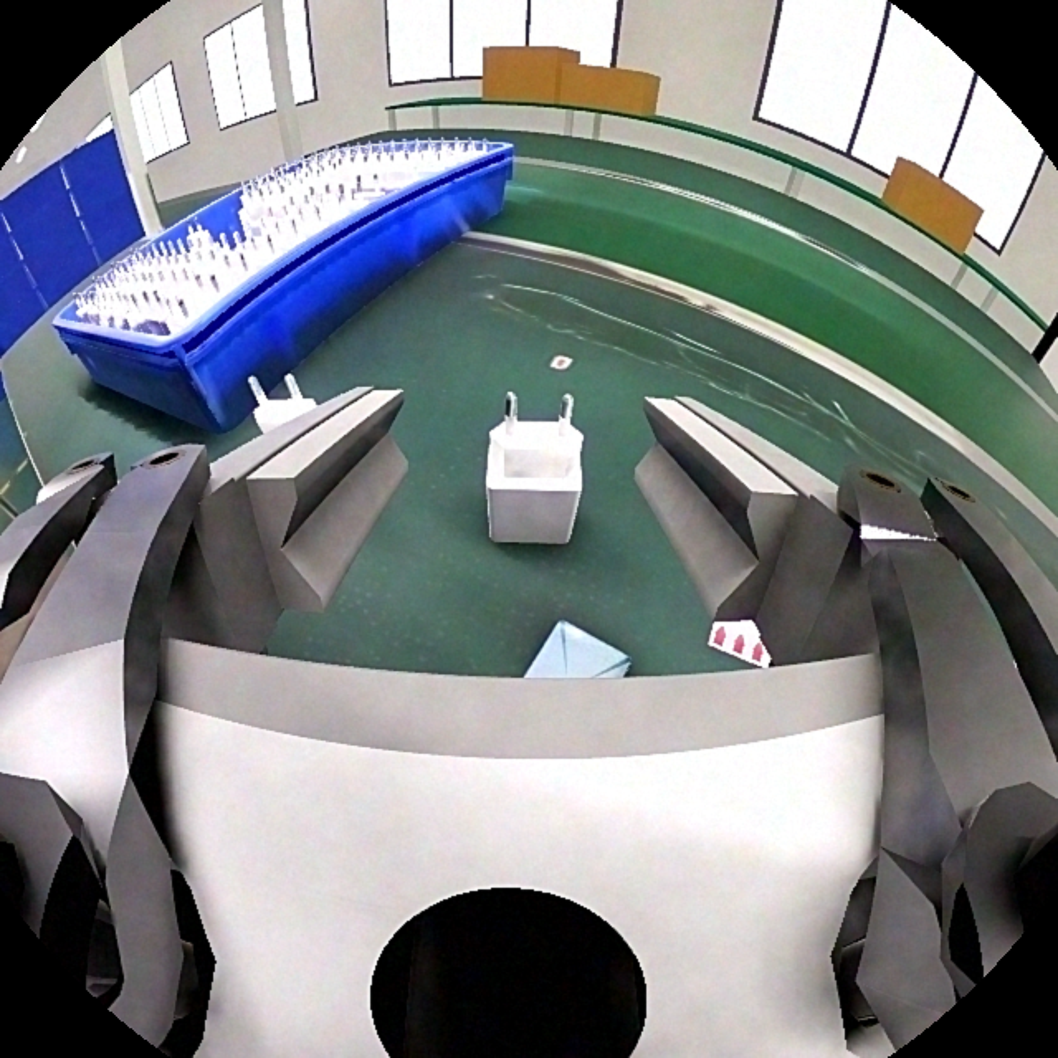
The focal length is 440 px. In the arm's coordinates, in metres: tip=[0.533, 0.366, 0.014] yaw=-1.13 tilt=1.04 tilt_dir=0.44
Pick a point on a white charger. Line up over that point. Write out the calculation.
White charger: at (534, 506)
Spot straight below the gripper: (516, 591)
Gap right in the picture ≈ 0.006 m
Gap up in the picture ≈ 0.024 m
Picture right, in the arm's axes = (cos(yaw), sin(yaw)) = (cos(-1.13), sin(-1.13)) = (0.427, -0.904)
Picture up, in the arm's axes = (-sin(yaw), cos(yaw)) = (0.904, 0.427)
Move = gap right × picture right + gap up × picture up = 0.006 × (0.427, -0.904) + 0.024 × (0.904, 0.427) = (0.024, 0.005) m
Target = tip + move = (0.533, 0.366) + (0.024, 0.005) = (0.557, 0.371) m
Length of the move = √(0.024² + 0.005²) = 0.025 m
Lined up before the move (within 0.02 m)? 0.025 ≥ 0.02, so no
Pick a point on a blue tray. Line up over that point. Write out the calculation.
Blue tray: at (321, 291)
Spot straight below the gripper: (516, 591)
Gap right in the picture ≈ -0.146 m
Gap up in the picture ≈ 0.198 m
Picture right, in the arm's axes = (cos(yaw), sin(yaw)) = (cos(-1.13), sin(-1.13)) = (0.427, -0.904)
Picture up, in the arm's axes = (-sin(yaw), cos(yaw)) = (0.904, 0.427)
Move = gap right × picture right + gap up × picture up = -0.146 × (0.427, -0.904) + 0.198 × (0.904, 0.427) = (0.117, 0.217) m
Target = tip + move = (0.533, 0.366) + (0.117, 0.217) = (0.650, 0.583) m
Length of the move = √(0.117² + 0.217²) = 0.247 m
Lined up before the move (within 0.02 m)? 0.247 ≥ 0.02, so no
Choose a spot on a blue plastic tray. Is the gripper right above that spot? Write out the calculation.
Blue plastic tray: at (116, 338)
Spot straight below the gripper: (516, 591)
Gap right in the picture ≈ -0.265 m
Gap up in the picture ≈ 0.115 m
Picture right, in the arm's axes = (cos(yaw), sin(yaw)) = (cos(-1.13), sin(-1.13)) = (0.427, -0.904)
Picture up, in the arm's axes = (-sin(yaw), cos(yaw)) = (0.904, 0.427)
Move = gap right × picture right + gap up × picture up = -0.265 × (0.427, -0.904) + 0.115 × (0.904, 0.427) = (-0.009, 0.289) m
Target = tip + move = (0.533, 0.366) + (-0.009, 0.289) = (0.524, 0.655) m
Length of the move = √((-0.009)² + 0.289²) = 0.289 m
Lined up (within 0.02 m)? 0.289 ≥ 0.02, so no
